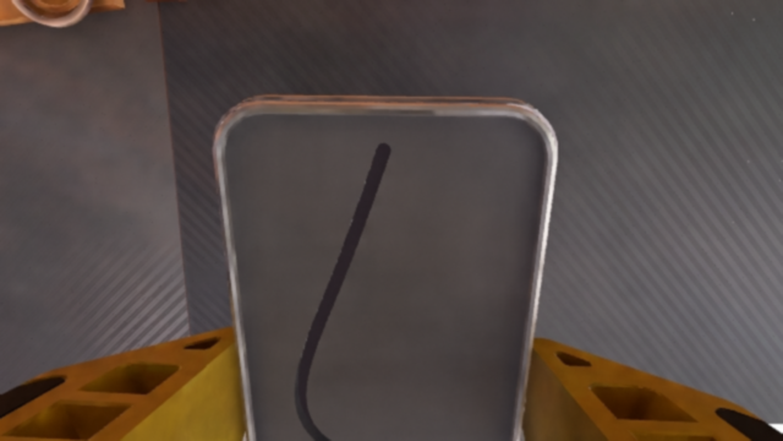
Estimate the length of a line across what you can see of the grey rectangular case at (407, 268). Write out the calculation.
Real size ≈ 5.9 cm
Edge pixels: (226, 268), (542, 268)
Apparent size = 542 − 226 = 316 px
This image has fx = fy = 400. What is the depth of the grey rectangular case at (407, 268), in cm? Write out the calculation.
Depth = focal length × real size ÷ apparent size = 400 × 5.9 ÷ 316 = 7.5 cm
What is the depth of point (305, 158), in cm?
7.0
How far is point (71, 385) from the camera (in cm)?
6.3
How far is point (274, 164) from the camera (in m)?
0.071
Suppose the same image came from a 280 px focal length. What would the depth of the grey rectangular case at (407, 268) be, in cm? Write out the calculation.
Depth = focal length × real size ÷ apparent size = 280 × 5.9 ÷ 316 = 5.2 cm
